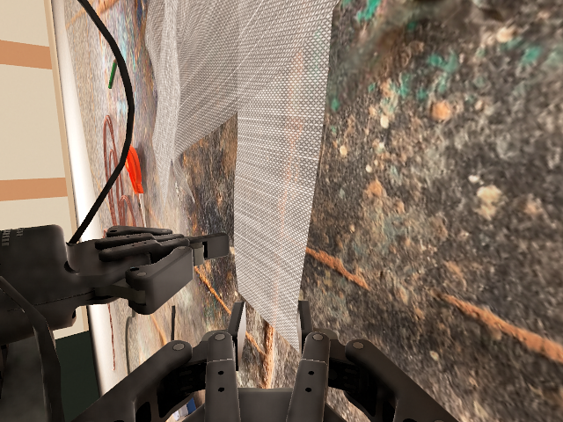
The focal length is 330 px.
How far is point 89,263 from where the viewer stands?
23.4cm

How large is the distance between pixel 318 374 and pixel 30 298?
0.181 m

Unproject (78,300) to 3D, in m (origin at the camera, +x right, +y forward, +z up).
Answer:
(-0.132, 0.214, -0.058)

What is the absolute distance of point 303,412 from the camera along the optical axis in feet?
0.364

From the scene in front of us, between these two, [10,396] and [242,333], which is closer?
[242,333]

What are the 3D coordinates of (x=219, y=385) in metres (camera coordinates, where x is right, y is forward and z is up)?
(-0.023, 0.123, -0.066)

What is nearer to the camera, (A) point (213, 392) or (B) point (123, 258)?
(A) point (213, 392)

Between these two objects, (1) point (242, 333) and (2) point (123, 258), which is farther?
(2) point (123, 258)

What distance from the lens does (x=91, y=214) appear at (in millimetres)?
283

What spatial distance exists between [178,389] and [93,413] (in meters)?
0.040

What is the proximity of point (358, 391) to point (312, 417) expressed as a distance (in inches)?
1.98

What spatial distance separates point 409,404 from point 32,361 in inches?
10.26

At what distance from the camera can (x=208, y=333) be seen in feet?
0.567

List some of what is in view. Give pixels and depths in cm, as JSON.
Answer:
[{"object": "orange handled scissors", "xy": [137, 186], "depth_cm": 61.6}]

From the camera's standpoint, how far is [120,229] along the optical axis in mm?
297

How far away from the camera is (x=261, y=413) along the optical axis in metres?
0.119

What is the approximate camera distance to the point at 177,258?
24.1cm

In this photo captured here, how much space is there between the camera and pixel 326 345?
0.153 metres
